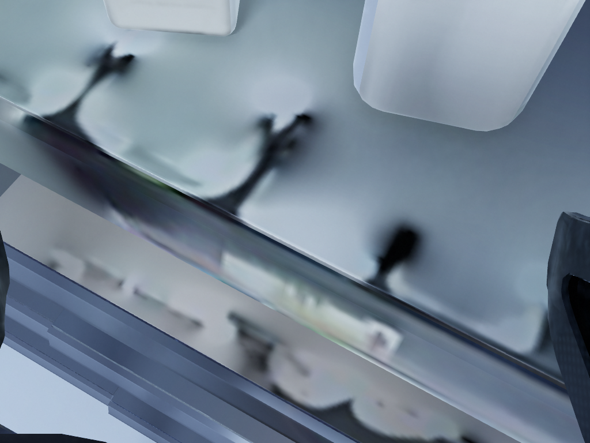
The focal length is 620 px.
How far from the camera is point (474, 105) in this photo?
29.4cm

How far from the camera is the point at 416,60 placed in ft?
0.910

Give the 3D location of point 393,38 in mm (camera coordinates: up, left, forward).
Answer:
(79, -43, 271)

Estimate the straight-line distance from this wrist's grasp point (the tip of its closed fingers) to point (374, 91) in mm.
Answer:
209

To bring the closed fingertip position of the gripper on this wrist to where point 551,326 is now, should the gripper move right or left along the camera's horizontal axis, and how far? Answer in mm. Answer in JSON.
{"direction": "right", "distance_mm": 47}

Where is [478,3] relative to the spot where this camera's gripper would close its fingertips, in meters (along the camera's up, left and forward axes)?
(0.090, -0.076, 0.136)

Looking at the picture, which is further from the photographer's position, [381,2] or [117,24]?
[117,24]

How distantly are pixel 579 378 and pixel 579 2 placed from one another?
0.196 meters

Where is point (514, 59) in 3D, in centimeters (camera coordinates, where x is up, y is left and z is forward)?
(6.9, -9.3, 26.4)

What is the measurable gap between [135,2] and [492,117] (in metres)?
0.190

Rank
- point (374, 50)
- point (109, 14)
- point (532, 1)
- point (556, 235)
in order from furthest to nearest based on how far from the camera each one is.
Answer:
point (109, 14), point (374, 50), point (532, 1), point (556, 235)

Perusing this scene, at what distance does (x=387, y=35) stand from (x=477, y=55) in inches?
1.55

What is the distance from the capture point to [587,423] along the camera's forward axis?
9.3 centimetres

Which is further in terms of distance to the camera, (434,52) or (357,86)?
(357,86)

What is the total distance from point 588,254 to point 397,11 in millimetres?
188

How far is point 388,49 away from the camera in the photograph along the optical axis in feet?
0.908

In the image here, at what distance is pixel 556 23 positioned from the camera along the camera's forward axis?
24.7 centimetres

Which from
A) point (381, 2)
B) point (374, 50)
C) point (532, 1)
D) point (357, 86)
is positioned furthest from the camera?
point (357, 86)

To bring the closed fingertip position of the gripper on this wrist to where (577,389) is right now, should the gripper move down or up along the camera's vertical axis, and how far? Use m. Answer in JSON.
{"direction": "down", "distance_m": 0.021}

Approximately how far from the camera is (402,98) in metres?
0.301

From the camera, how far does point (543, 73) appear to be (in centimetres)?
28.2

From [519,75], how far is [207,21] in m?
0.162

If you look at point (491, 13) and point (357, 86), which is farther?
point (357, 86)

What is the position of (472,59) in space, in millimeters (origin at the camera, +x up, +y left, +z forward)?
(70, -77, 270)

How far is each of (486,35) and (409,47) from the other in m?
0.032

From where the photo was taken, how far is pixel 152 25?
13.25 inches

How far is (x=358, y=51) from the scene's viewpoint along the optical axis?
298 mm
